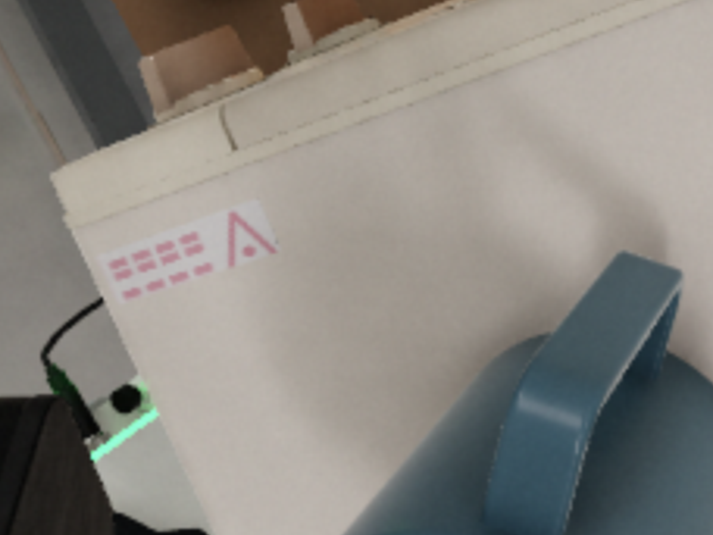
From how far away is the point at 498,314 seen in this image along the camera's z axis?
33.2 cm

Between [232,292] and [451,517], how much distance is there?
130 mm

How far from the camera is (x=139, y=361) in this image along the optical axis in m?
0.388

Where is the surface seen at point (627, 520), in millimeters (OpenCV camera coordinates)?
(51, 47, 258)

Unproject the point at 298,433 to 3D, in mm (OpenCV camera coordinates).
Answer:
(-14, 43, 372)

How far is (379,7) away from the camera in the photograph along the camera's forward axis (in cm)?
54.2

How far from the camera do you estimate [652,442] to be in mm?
281

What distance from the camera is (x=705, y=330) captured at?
1.015ft

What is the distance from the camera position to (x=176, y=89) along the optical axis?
1.280 ft

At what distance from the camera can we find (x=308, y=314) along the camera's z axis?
1.171 feet

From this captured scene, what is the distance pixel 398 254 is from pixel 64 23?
1.235 m

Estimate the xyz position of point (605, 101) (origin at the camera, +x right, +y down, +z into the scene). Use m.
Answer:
(0.055, -0.037, 0.301)

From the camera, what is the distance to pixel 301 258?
0.352m

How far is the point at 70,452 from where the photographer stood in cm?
11.5
